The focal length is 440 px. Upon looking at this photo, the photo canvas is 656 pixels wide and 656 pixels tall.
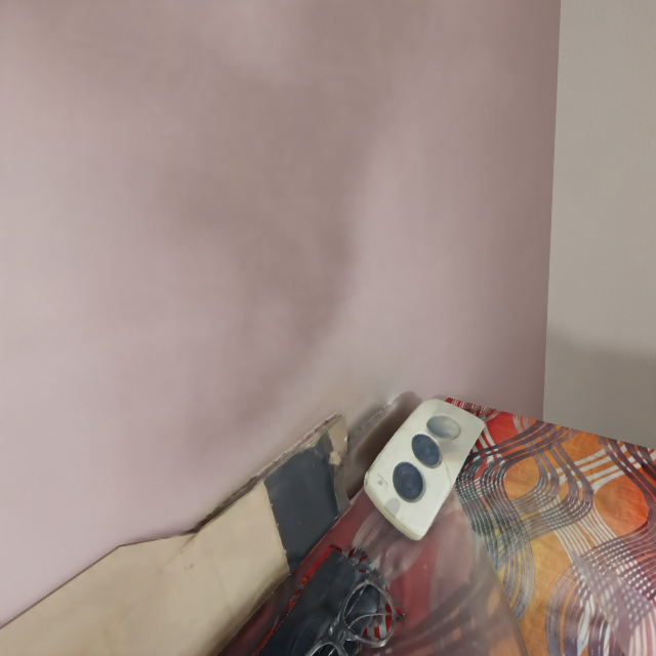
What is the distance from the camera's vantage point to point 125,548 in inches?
14.47

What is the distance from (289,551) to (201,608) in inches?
4.36

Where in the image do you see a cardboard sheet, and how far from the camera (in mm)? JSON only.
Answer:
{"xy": [197, 602], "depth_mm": 407}

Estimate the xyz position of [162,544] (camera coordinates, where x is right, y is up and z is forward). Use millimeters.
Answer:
(-147, -192, 390)

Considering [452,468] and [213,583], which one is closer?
[213,583]

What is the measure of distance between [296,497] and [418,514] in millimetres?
143

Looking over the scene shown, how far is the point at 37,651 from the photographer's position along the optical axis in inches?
12.53

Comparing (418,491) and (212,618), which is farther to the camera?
(418,491)

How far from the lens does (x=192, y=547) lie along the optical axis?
40.9 cm

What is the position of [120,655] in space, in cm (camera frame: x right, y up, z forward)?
(-16.9, -26.6, 35.8)

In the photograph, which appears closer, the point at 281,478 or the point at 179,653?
the point at 179,653

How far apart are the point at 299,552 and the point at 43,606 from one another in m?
0.255

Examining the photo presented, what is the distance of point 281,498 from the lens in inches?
19.11

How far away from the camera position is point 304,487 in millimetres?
513

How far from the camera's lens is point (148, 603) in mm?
377

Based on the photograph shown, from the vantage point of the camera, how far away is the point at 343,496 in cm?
55.8

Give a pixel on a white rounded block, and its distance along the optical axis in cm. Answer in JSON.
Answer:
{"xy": [410, 497], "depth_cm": 52.4}

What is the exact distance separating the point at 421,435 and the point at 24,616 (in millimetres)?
456

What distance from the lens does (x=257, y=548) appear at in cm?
45.8
